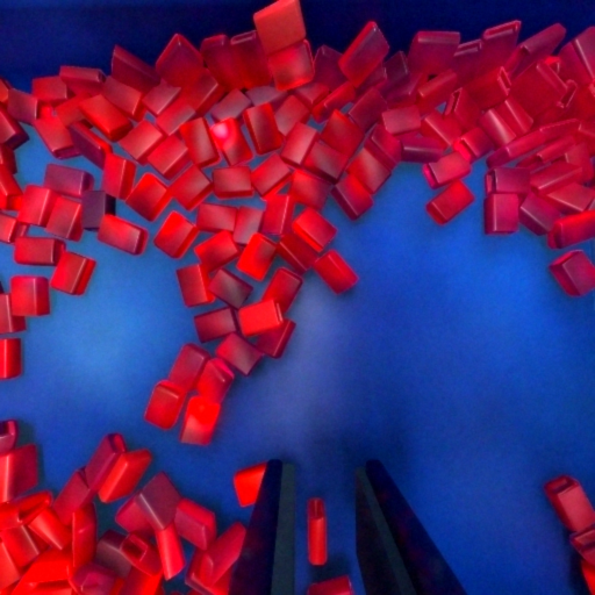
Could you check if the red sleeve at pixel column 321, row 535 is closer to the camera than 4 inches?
Yes
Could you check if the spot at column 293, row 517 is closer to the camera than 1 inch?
No
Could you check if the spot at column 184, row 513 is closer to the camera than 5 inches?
Yes
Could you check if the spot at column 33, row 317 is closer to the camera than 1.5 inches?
No
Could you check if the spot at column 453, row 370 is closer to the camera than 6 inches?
Yes
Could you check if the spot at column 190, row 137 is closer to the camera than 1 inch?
No
